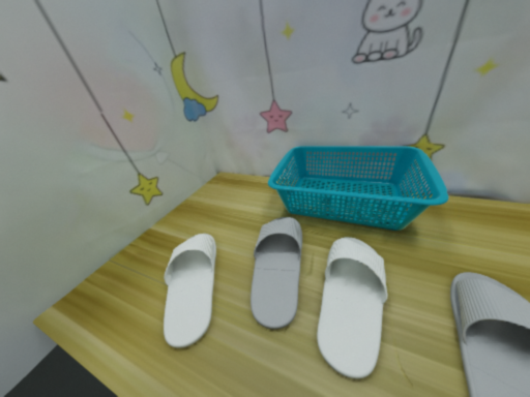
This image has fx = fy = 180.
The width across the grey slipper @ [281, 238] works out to 9.0 cm.
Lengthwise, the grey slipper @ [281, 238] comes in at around 20.7 cm.
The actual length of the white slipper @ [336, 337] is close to 22.7 cm.
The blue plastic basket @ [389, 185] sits 52.1 cm from the camera.
